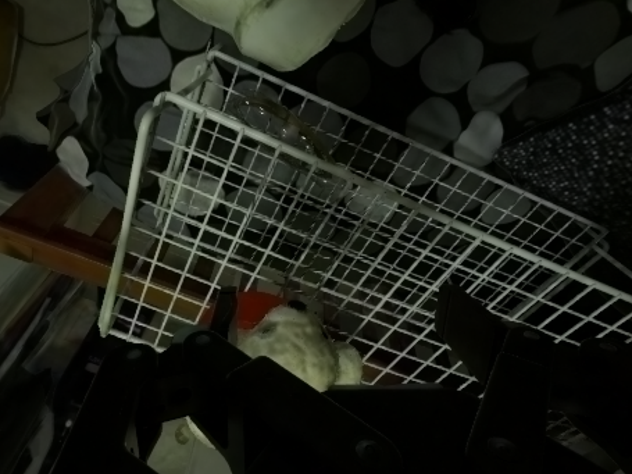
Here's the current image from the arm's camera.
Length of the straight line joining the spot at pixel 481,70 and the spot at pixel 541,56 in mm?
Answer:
Roughly 67 millimeters.
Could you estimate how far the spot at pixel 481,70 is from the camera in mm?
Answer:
Roughly 544 millimeters.
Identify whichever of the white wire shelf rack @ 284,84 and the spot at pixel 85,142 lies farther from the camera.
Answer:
The spot at pixel 85,142.
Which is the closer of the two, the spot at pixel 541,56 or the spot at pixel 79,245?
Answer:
The spot at pixel 541,56.
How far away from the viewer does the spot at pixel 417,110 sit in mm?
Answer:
Roughly 560 millimeters.
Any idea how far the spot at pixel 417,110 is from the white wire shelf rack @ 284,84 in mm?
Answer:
Roughly 240 millimeters.
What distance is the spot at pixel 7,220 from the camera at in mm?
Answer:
Roughly 565 millimeters.
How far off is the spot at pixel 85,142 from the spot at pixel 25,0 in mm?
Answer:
Roughly 918 millimeters.
